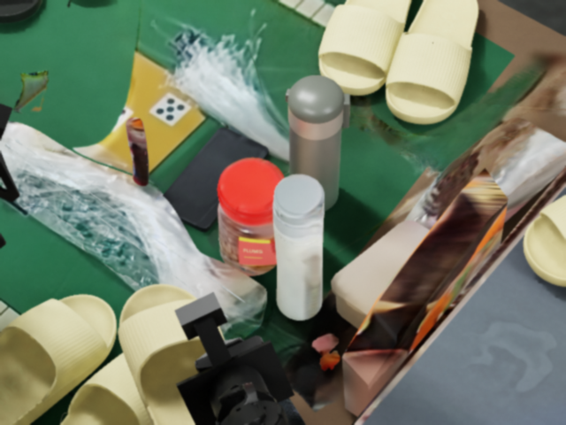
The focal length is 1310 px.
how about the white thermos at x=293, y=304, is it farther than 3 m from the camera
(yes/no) no
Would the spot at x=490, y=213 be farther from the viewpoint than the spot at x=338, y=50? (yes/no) no
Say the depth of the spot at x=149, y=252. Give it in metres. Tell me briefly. Estimated at 1.66 m.
